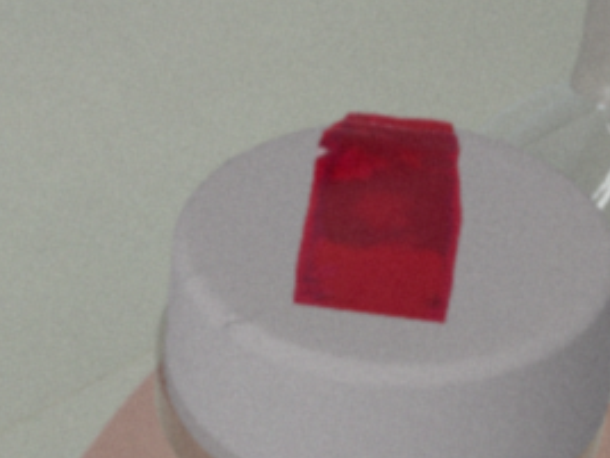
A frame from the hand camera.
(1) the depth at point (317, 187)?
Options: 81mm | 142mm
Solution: 142mm
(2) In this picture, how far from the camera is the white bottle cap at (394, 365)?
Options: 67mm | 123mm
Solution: 123mm
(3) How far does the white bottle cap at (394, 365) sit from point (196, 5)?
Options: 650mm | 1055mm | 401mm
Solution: 401mm
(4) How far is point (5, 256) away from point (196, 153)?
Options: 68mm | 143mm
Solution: 68mm
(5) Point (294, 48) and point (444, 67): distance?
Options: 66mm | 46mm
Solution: 46mm
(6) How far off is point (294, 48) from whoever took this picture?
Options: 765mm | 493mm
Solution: 493mm
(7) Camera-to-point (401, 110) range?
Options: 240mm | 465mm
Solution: 465mm
